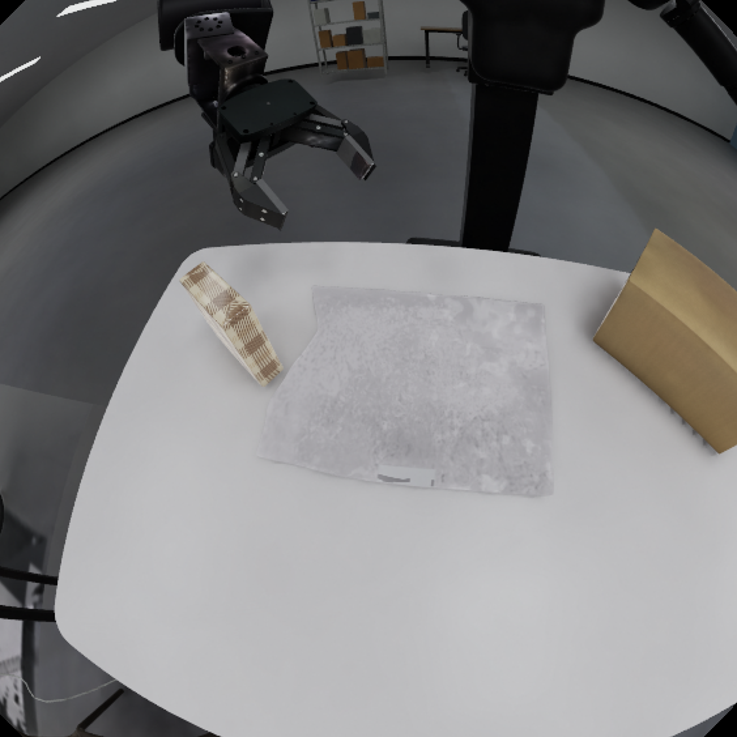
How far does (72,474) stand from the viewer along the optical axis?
1122mm

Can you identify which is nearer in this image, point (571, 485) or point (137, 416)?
point (571, 485)

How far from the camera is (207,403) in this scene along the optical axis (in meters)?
0.344

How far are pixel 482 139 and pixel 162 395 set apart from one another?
33.54 inches

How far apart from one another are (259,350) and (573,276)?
397mm

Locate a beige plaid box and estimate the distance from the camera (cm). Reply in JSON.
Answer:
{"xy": [241, 336], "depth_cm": 28.0}

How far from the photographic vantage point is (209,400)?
345mm

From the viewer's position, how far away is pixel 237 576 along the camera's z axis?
0.251m

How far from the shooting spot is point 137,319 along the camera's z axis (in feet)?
5.181

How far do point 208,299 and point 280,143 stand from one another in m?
0.160

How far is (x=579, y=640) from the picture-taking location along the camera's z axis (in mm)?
191

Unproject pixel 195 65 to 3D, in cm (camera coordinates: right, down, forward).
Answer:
(-15.9, -28.2, 20.4)

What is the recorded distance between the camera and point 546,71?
14.87 inches

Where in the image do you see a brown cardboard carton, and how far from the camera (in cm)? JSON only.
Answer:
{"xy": [681, 301], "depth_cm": 23.2}

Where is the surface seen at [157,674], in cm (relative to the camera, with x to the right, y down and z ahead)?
(-20.2, 29.6, 19.3)

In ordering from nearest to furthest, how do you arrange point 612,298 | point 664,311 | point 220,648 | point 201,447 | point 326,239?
1. point 220,648
2. point 664,311
3. point 201,447
4. point 612,298
5. point 326,239

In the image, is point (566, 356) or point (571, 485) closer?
point (571, 485)

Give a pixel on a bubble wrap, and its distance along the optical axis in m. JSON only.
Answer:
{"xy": [478, 413], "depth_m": 0.307}

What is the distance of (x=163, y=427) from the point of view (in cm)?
33.2

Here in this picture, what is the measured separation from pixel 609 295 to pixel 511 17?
1.554 feet
